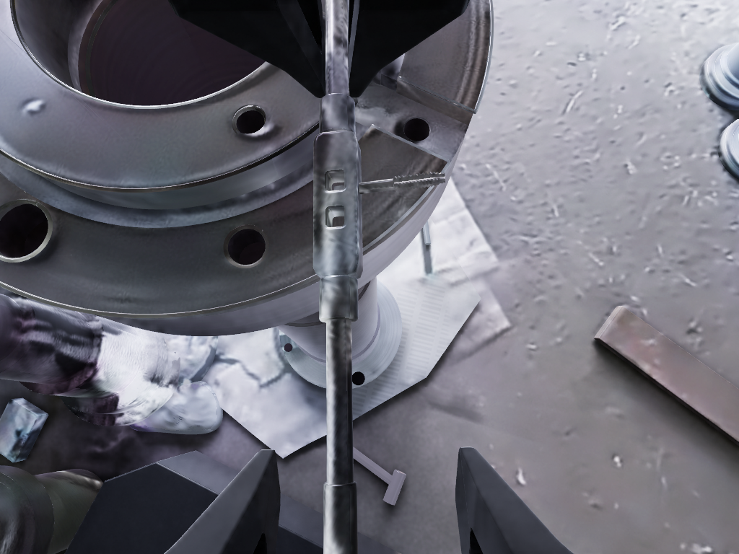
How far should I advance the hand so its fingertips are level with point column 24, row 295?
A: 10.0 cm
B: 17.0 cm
A: 10.0 cm
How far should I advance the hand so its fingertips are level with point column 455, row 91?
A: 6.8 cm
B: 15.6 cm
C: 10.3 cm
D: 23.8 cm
B: 15.6 cm
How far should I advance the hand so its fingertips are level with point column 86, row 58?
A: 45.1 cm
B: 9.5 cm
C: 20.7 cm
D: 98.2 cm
C: 20.7 cm
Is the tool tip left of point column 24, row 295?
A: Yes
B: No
B: No
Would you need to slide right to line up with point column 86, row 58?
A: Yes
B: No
B: No
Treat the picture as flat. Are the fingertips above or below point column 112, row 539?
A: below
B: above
B: above
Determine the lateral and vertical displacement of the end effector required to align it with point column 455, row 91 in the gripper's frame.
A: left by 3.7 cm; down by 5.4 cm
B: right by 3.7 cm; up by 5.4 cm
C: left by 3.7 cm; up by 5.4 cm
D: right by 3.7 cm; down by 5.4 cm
B: right by 3.7 cm; up by 5.4 cm
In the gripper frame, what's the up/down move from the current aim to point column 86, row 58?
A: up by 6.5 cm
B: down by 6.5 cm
A: up by 6.5 cm
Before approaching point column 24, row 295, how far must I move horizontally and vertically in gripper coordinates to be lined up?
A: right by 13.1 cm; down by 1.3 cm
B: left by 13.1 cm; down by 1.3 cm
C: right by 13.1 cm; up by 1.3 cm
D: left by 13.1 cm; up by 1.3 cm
B: left by 13.1 cm; down by 1.3 cm
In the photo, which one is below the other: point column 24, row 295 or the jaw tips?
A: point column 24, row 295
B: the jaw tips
B: the jaw tips
